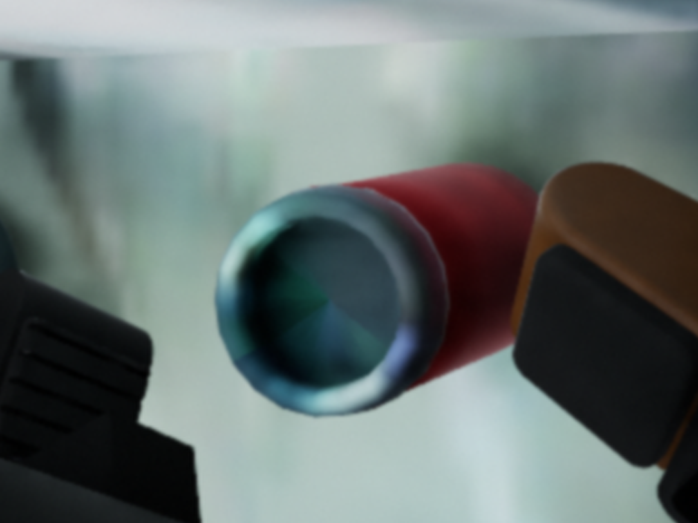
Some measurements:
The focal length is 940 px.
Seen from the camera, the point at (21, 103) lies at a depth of 24.9 cm.
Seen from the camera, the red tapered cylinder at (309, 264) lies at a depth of 12.7 cm.
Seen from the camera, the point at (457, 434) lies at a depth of 21.4 cm.
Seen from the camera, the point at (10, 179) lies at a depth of 25.2 cm.
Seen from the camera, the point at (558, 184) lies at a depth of 11.1 cm.
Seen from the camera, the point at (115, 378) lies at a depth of 12.9 cm.
